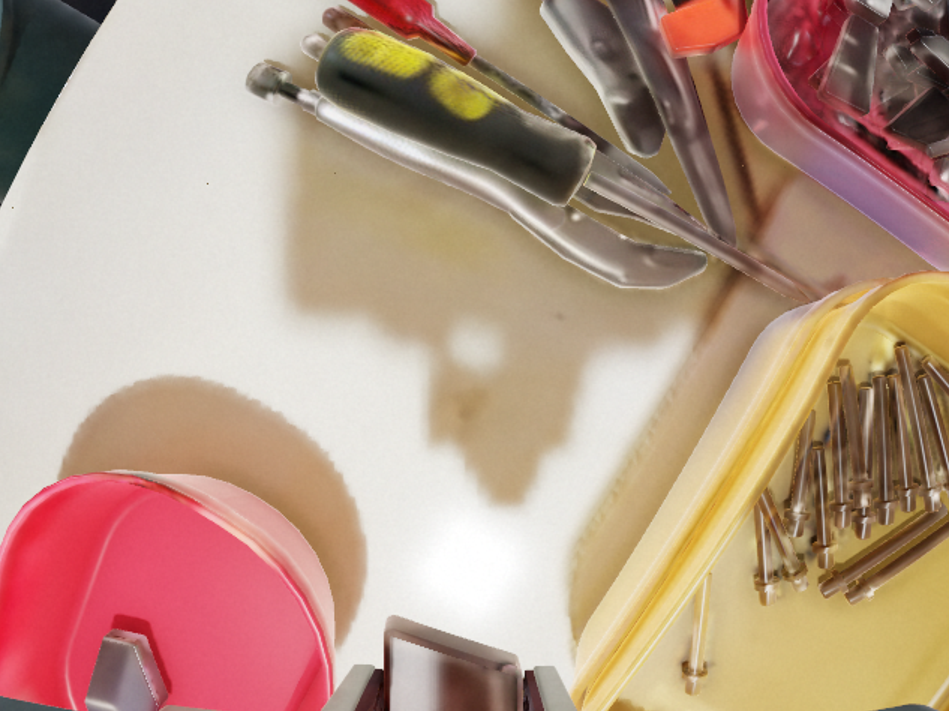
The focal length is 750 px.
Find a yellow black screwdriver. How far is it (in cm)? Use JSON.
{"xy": [371, 75], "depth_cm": 23.3}
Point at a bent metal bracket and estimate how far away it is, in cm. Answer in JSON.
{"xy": [928, 51], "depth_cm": 20.8}
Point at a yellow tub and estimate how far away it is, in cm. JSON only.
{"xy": [657, 557], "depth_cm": 22.8}
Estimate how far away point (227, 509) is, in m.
0.235
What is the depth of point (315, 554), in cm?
28.4
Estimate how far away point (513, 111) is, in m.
0.241
